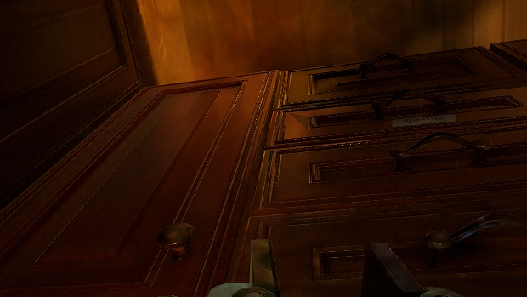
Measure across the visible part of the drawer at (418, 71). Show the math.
Real size ~ 36.5 cm
Edge pixels: (277, 89), (508, 61)
Size in the image = sqrt((508 - 277)**2 + (89 - 61)**2) = 233 px
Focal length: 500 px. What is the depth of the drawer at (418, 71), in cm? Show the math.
Depth = focal length * real size / size in the image = 500 * 36.5 / 233 = 78.3 cm
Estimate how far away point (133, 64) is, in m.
0.989
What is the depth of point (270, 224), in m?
0.431
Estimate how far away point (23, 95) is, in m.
0.629
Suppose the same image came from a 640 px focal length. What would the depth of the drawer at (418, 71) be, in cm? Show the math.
Depth = focal length * real size / size in the image = 640 * 36.5 / 233 = 100.3 cm
